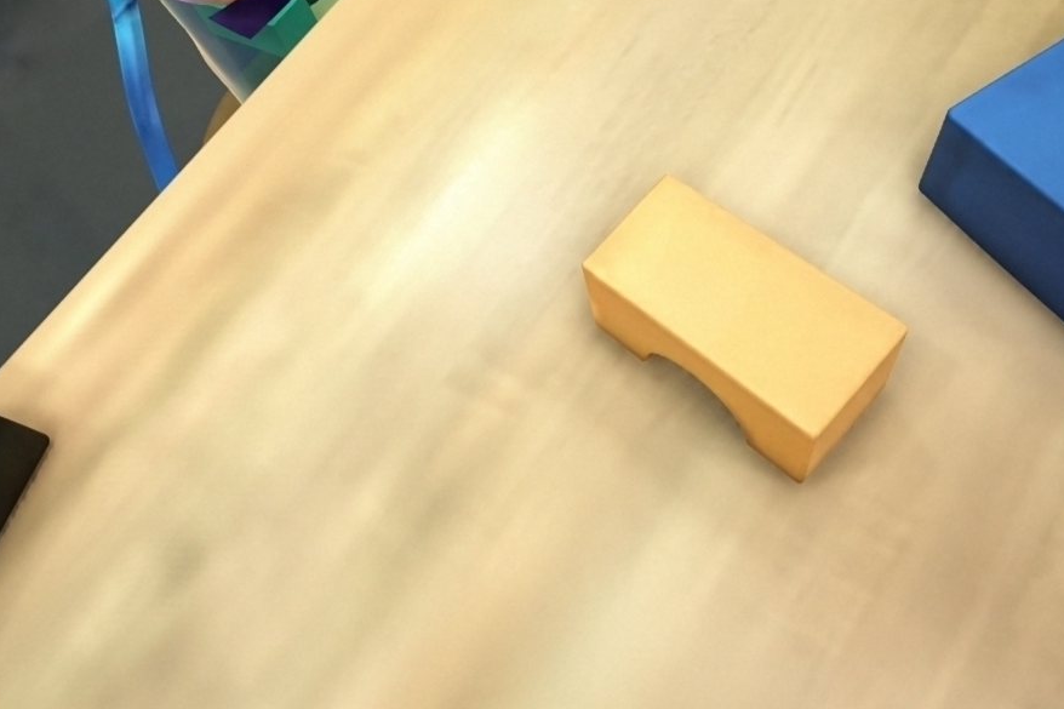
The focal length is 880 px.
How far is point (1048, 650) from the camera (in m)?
0.21
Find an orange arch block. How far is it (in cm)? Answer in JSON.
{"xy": [722, 292], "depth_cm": 22.9}
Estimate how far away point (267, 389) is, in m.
0.29
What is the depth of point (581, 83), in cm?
32.6
